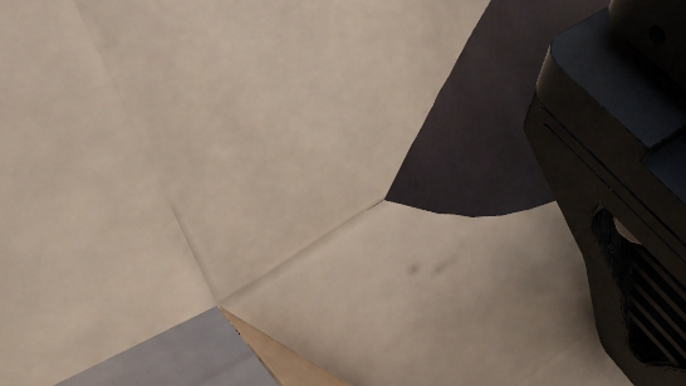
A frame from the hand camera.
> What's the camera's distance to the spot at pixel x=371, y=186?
About 5.2 inches from the camera.
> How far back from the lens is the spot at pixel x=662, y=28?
Approximately 3.3 inches.
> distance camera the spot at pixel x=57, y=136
The depth is 3.9 inches.
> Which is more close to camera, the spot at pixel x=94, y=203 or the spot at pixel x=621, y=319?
Looks like the spot at pixel x=94, y=203.
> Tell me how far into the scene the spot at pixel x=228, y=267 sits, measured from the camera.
The spot at pixel x=228, y=267 sits about 4.7 inches away.
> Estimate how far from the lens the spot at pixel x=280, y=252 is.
Around 4.8 inches.
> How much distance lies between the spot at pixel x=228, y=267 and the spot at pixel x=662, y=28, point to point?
2.8 inches
